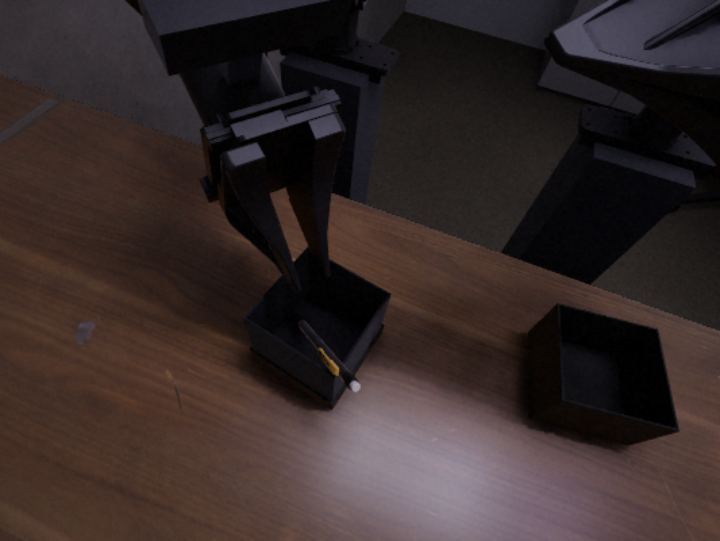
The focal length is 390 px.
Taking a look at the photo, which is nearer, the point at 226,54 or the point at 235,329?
the point at 226,54

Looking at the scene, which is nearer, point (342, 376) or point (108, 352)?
point (342, 376)

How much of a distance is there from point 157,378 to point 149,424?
38mm

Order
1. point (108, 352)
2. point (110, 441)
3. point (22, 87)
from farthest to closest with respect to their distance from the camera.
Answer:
1. point (22, 87)
2. point (108, 352)
3. point (110, 441)

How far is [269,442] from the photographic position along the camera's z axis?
32.0cm

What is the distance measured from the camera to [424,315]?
399mm

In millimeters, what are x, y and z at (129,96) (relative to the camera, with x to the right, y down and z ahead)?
(-529, -397, 897)

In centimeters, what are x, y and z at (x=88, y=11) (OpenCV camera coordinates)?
(-51.8, -49.3, 74.6)

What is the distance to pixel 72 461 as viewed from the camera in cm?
30.0

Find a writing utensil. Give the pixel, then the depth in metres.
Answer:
(314, 337), 0.315 metres

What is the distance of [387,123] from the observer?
1985mm

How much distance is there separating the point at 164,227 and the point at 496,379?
377 mm

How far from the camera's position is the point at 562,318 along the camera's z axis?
365 millimetres

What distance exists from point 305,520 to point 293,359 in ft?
0.391

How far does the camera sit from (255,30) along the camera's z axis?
17.5 centimetres

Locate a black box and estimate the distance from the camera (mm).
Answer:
(608, 369), 382 mm

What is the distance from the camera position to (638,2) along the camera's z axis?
0.519ft

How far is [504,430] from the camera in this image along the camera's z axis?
0.344 metres

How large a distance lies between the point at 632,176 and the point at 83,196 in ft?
2.362
